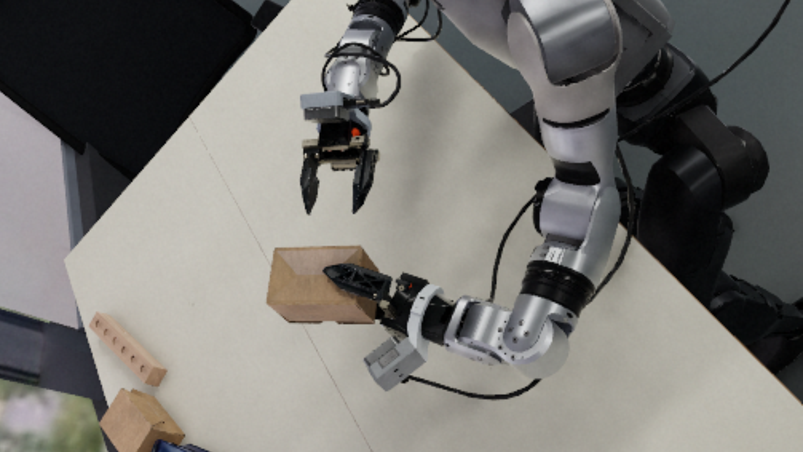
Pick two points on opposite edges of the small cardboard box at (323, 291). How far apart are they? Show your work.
True span ≈ 8.5 cm
Endpoints: (323, 246), (323, 321)
Apparent span = 321 - 246 = 75 px
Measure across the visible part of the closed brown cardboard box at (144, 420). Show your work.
True span ≈ 9.2 cm
Endpoints: (114, 445), (162, 406)
Apparent span = sqrt((162 - 114)^2 + (445 - 406)^2) = 62 px
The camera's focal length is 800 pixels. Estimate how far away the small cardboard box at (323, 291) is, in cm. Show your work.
Depth = focal length * true span / apparent span = 800 * 8.5 / 75 = 90.7 cm
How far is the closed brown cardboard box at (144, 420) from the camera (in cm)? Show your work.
Depth = focal length * true span / apparent span = 800 * 9.2 / 62 = 118.7 cm
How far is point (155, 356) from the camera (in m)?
1.290
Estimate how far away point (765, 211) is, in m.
1.508
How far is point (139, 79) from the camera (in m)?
2.189
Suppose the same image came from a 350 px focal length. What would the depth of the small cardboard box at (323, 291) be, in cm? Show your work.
Depth = focal length * true span / apparent span = 350 * 8.5 / 75 = 39.7 cm
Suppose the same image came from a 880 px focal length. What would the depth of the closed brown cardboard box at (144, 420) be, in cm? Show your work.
Depth = focal length * true span / apparent span = 880 * 9.2 / 62 = 130.6 cm
